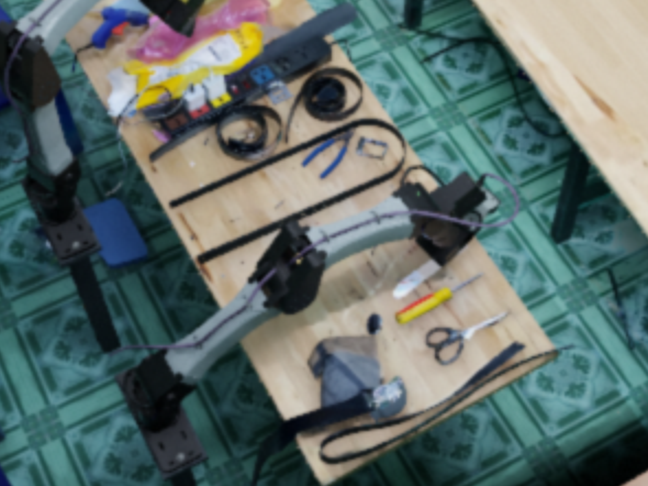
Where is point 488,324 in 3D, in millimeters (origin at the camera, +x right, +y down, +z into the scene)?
(295, 145, 2221)

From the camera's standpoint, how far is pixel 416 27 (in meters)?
3.273

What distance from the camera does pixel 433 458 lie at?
2.675m

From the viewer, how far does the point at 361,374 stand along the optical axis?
7.067 feet

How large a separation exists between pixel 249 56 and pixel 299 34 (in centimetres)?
18.8

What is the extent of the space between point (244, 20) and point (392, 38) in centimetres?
87.9

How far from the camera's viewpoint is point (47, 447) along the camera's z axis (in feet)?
8.908

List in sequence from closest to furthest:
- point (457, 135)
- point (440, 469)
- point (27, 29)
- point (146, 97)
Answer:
1. point (27, 29)
2. point (146, 97)
3. point (440, 469)
4. point (457, 135)

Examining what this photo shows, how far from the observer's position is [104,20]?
2.589 meters

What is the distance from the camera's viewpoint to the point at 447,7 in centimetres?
331.1

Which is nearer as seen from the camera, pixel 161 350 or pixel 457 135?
pixel 161 350

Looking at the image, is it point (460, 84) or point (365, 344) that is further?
point (460, 84)

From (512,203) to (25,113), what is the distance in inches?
52.15

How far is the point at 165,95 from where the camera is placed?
2.425 metres

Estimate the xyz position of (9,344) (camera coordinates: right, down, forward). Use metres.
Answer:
(-0.698, 0.223, 2.840)

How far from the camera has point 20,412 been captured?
2.757 m

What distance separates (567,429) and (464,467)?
24.3 centimetres
